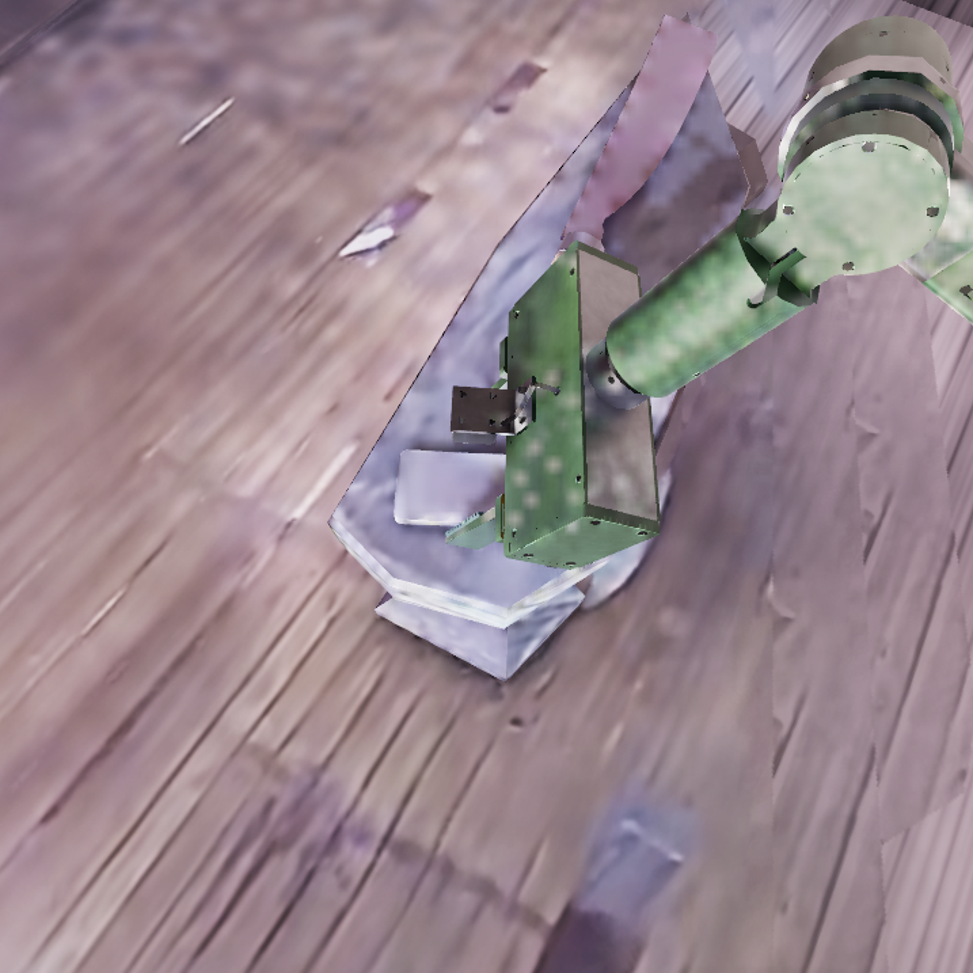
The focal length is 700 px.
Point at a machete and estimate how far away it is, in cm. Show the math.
Position in the image: (680, 53)
Endpoints: (609, 137), (659, 161)
Apparent size = √((659 - 609)² + (161 - 137)²) = 55 px
Actual size ≈ 5.0 cm
Depth = focal length × actual size / apparent size = 700 × 5.0 / 55 = 63.6 cm
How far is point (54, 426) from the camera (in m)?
0.607
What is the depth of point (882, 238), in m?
0.235
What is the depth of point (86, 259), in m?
0.688
